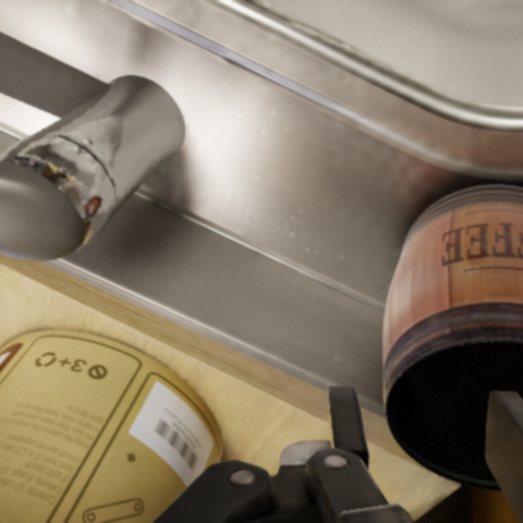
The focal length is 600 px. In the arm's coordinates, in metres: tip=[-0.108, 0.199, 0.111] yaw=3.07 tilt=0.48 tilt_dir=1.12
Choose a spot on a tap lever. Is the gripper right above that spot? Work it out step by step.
Tap lever: pixel (11, 207)
Spot straight below the gripper: (431, 173)
Error right in the picture ≈ -0.142 m
Error up in the picture ≈ 0.029 m, after correcting for the viewing angle (in raw pixels, the point is below the landing spot)
Picture right, in the arm's axes = (cos(yaw), sin(yaw)) = (cos(3.07), sin(3.07)) = (-0.997, 0.072)
Picture up, in the arm's axes = (-sin(yaw), cos(yaw)) = (-0.072, -0.997)
Move = error right × picture right + error up × picture up = -0.142 × (-0.997, 0.072) + 0.029 × (-0.072, -0.997) = (0.139, -0.039) m
Goal = tip + move = (-0.108, 0.199) + (0.139, -0.039) = (0.031, 0.160) m
Distance to move = √(0.139² + (-0.039)²) = 0.144 m
Lined up (within 0.02 m)? 0.144 ≥ 0.02, so no
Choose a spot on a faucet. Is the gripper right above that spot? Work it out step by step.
Faucet: pixel (7, 71)
Spot straight below the gripper: (431, 173)
Error right in the picture ≈ -0.177 m
Error up in the picture ≈ 0.053 m
Picture right, in the arm's axes = (cos(yaw), sin(yaw)) = (cos(3.07), sin(3.07)) = (-0.997, 0.072)
Picture up, in the arm's axes = (-sin(yaw), cos(yaw)) = (-0.072, -0.997)
Move = error right × picture right + error up × picture up = -0.177 × (-0.997, 0.072) + 0.053 × (-0.072, -0.997) = (0.173, -0.066) m
Goal = tip + move = (-0.108, 0.199) + (0.173, -0.066) = (0.065, 0.133) m
Distance to move = √(0.173² + (-0.066)²) = 0.185 m
Lined up (within 0.02 m)? 0.185 ≥ 0.02, so no
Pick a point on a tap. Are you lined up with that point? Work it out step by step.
Tap: pixel (123, 130)
Spot straight below the gripper: (431, 173)
Error right in the picture ≈ -0.128 m
Error up in the picture ≈ 0.033 m
Picture right, in the arm's axes = (cos(yaw), sin(yaw)) = (cos(3.07), sin(3.07)) = (-0.997, 0.072)
Picture up, in the arm's axes = (-sin(yaw), cos(yaw)) = (-0.072, -0.997)
Move = error right × picture right + error up × picture up = -0.128 × (-0.997, 0.072) + 0.033 × (-0.072, -0.997) = (0.125, -0.042) m
Goal = tip + move = (-0.108, 0.199) + (0.125, -0.042) = (0.017, 0.157) m
Distance to move = √(0.125² + (-0.042)²) = 0.132 m
Lined up (within 0.02 m)? 0.132 ≥ 0.02, so no
